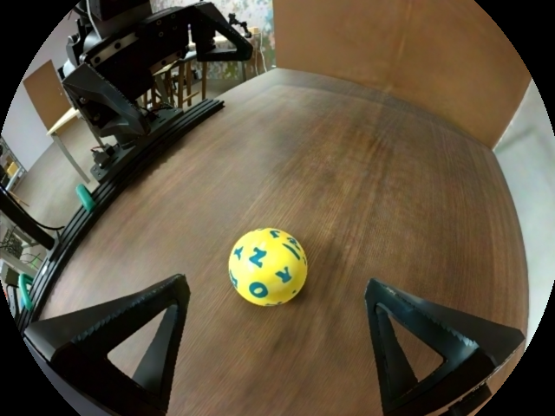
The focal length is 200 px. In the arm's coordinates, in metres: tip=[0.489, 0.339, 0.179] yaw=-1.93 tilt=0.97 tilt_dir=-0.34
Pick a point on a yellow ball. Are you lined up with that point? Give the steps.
Yellow ball: pixel (275, 261)
Going straight down, the gripper lands at: (279, 308)
Gap right in the image: about -0.002 m
Gap up in the image: about 0.026 m
Image right, in the arm's axes = (cos(yaw), sin(yaw)) = (cos(-1.93), sin(-1.93)) = (-0.352, -0.936)
Image up, in the arm's axes = (-sin(yaw), cos(yaw)) = (0.936, -0.352)
Move = gap right * image right + gap up * image up = -0.002 * (-0.352, -0.936) + 0.026 * (0.936, -0.352) = (0.025, -0.007) m
Target = tip + move = (0.489, 0.339) + (0.025, -0.007) = (0.514, 0.332) m
Length of the move = sqrt(0.025^2 + (-0.007)^2) = 0.026 m
Lined up (within 0.02 m)? 0.026 >= 0.02, so no
